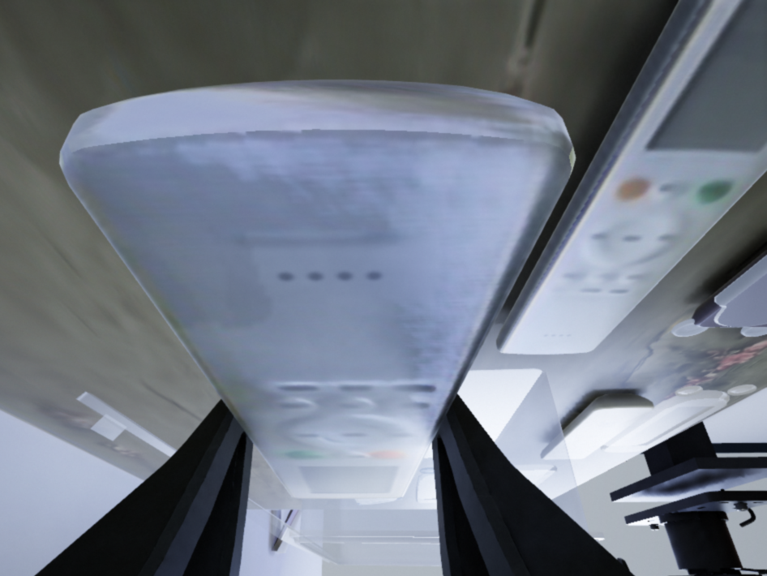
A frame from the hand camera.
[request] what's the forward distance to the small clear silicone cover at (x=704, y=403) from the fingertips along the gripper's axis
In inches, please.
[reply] 5.0 inches.
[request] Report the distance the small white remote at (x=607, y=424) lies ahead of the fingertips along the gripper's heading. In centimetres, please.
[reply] Something like 12.8 centimetres.
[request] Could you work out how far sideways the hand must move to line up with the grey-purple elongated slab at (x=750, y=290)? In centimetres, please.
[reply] About 17.6 centimetres right, I think.
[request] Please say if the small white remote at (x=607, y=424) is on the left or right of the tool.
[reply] I'm going with right.
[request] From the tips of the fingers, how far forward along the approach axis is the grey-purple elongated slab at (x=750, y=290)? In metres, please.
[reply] 0.072 metres forward.
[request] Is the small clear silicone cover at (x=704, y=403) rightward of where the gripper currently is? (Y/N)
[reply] Y
